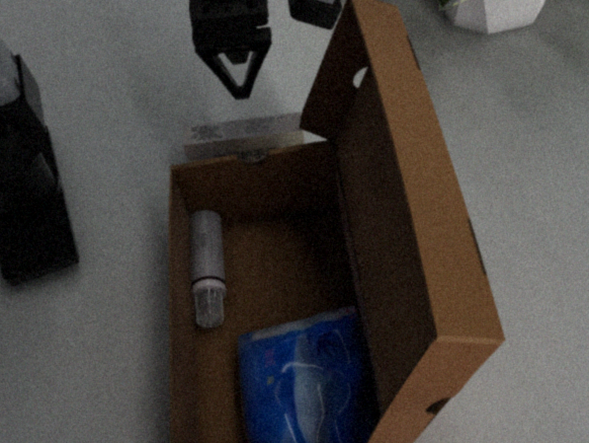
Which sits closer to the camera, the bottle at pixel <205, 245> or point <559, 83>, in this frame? The bottle at pixel <205, 245>
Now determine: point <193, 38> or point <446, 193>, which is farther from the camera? Point <193, 38>
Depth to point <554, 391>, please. 60.8 centimeters
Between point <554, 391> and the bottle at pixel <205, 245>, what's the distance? 32.5 centimeters
